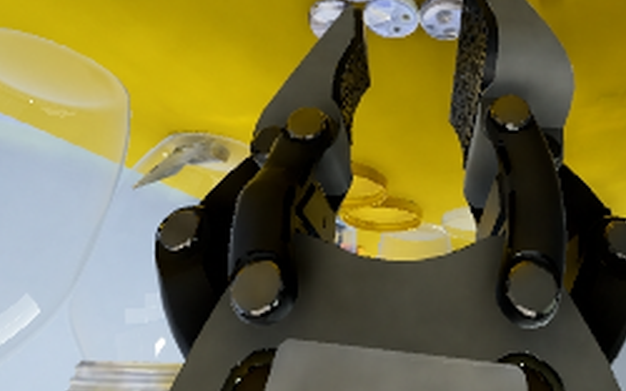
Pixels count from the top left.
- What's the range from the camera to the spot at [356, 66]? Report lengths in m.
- 0.108m
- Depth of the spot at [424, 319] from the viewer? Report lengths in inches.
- 2.7in
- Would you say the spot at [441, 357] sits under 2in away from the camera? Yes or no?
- no
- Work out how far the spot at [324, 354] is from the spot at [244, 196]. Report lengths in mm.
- 29mm
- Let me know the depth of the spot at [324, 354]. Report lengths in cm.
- 7.1cm
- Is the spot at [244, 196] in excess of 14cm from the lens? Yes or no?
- no
